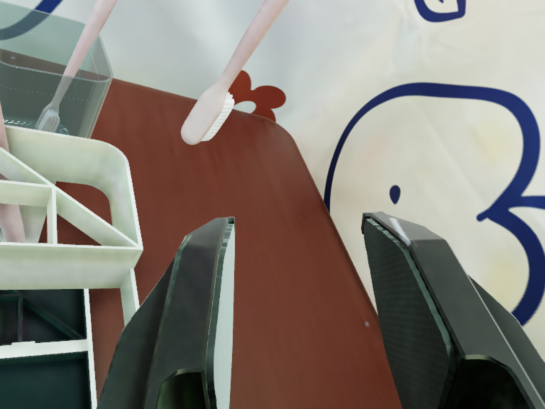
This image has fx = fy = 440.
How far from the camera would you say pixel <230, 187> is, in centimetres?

Approximately 45 centimetres

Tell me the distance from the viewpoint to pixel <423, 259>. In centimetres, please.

Approximately 7 centimetres

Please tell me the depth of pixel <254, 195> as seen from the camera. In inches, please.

Approximately 18 inches

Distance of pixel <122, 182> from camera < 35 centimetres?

Yes

